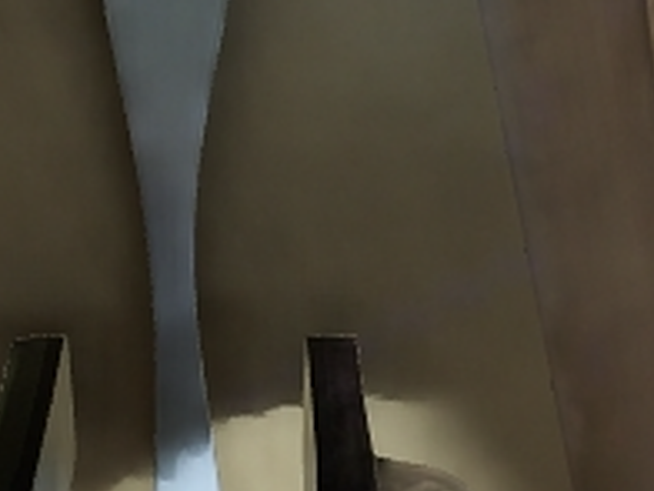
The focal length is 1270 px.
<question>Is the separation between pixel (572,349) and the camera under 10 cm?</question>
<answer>no</answer>
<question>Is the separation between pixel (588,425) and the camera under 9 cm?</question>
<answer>no</answer>
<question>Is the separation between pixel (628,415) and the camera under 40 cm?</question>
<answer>yes</answer>
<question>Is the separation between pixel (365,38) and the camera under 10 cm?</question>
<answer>no</answer>
